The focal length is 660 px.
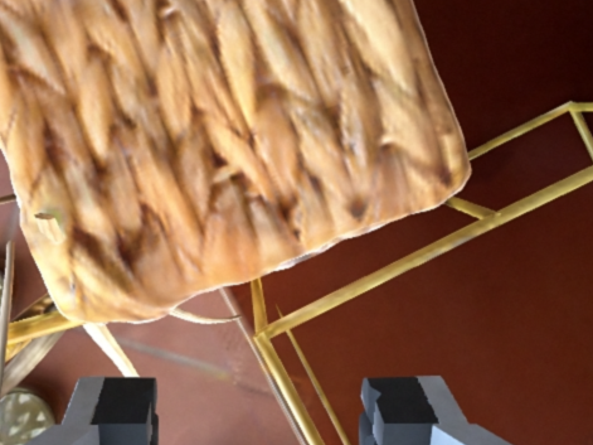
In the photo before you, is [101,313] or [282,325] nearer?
[101,313]

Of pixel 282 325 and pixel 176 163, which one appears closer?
pixel 176 163

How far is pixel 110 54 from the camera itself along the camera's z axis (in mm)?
206

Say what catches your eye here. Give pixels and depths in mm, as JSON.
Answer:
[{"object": "woven brown basket", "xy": [251, 49], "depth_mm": 207}]

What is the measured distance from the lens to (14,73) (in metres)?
0.200

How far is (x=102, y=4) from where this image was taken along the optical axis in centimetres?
20.5

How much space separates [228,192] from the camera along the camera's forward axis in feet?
0.711

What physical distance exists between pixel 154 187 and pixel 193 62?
1.66 inches

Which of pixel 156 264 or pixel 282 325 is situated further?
pixel 282 325

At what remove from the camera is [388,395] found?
12.2 cm

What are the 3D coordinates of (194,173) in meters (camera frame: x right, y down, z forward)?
(-0.034, -0.016, 0.213)

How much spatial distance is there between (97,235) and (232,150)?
5.3 centimetres

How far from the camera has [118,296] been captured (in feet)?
0.703

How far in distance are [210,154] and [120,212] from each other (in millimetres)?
36

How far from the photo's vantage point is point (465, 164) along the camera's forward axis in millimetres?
223

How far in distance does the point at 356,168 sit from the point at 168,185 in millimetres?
61

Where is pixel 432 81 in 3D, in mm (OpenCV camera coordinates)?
(42, -45, 213)

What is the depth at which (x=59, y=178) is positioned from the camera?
0.207 meters
